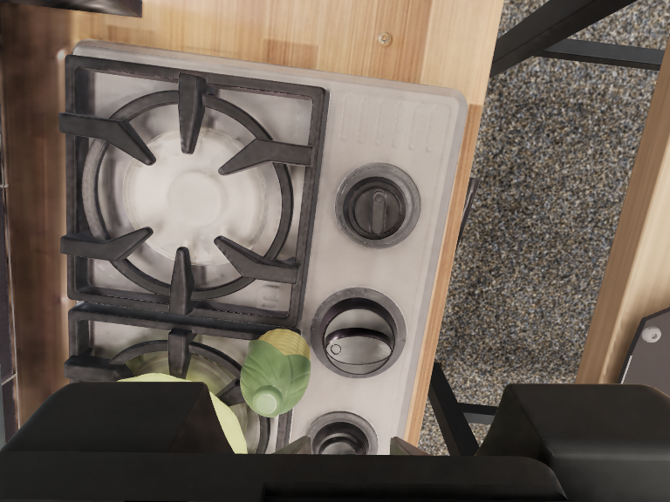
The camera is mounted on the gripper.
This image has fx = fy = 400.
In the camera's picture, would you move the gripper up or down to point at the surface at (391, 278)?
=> up
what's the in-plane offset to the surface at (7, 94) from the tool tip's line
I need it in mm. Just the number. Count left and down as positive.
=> 197, -116
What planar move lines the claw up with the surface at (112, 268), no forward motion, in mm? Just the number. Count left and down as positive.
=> 142, -20
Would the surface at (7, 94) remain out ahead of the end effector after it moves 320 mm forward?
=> Nope
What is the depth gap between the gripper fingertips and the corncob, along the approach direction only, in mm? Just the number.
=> 54
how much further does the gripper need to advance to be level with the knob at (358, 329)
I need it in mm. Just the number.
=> 85
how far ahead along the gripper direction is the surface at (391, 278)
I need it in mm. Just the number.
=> 104
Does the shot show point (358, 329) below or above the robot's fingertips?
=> Above
